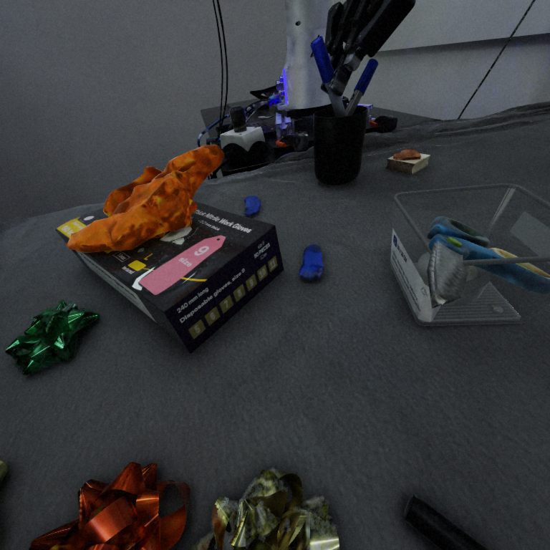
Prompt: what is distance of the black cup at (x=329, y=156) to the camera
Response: Along the camera's viewing axis, the black cup at (x=329, y=156) is 39.2 centimeters out.

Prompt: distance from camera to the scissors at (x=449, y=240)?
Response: The scissors at (x=449, y=240) lie at roughly 14.8 centimeters from the camera.

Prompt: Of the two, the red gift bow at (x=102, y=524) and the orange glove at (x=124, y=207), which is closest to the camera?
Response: Depth-wise, of the red gift bow at (x=102, y=524) and the orange glove at (x=124, y=207), the nearer is the red gift bow.

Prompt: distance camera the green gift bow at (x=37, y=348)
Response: The depth at the green gift bow at (x=37, y=348) is 21.1 centimeters.

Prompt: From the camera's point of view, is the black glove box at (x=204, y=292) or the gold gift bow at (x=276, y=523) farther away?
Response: In this photo, of the gold gift bow at (x=276, y=523) and the black glove box at (x=204, y=292), the more distant one is the black glove box.

